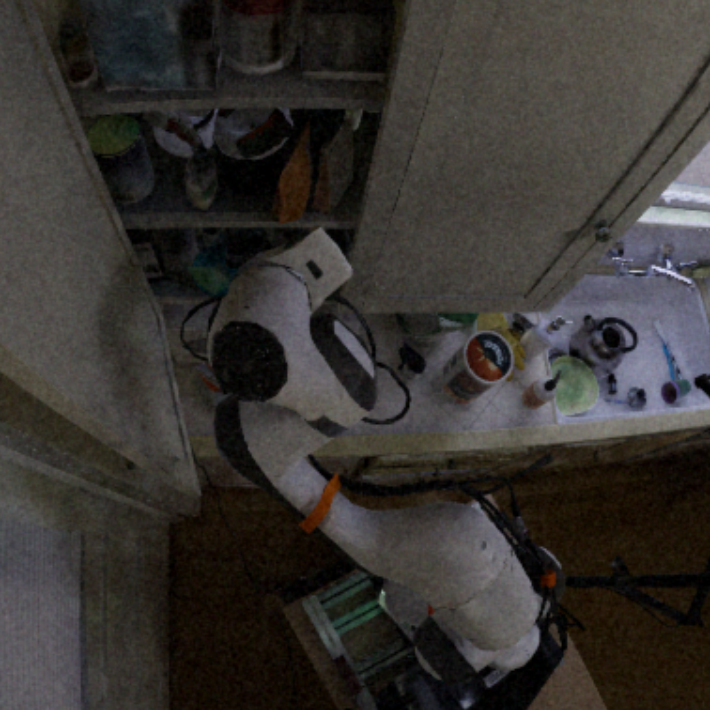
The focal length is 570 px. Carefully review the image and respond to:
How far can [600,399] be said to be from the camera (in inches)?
70.81

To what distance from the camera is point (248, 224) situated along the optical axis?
890 millimetres

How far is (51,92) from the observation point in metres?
0.49

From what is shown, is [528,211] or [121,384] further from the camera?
[528,211]

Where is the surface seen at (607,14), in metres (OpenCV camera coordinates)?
(0.288, -0.357, 0.500)

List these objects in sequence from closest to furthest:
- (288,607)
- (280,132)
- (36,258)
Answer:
1. (36,258)
2. (280,132)
3. (288,607)

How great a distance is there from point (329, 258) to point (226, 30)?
0.30 metres

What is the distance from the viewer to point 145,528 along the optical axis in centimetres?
171.2

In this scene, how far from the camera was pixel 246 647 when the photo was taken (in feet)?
6.67

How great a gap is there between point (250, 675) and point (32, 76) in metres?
2.21

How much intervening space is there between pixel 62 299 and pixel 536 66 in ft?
1.84

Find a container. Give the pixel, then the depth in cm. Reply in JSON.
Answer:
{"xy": [241, 12], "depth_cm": 54.2}

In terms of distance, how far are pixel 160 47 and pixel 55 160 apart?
0.19m

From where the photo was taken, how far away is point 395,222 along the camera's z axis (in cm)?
87.7

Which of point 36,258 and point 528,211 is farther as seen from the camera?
point 528,211

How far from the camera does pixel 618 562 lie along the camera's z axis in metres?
1.00

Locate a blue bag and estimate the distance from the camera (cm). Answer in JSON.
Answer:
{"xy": [145, 32], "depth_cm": 51.5}

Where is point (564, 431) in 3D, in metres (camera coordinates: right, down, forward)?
(0.599, 0.219, 1.545)

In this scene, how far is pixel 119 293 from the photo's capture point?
2.284 ft

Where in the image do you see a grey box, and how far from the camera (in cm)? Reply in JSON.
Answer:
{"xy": [335, 21], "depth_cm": 55.4}
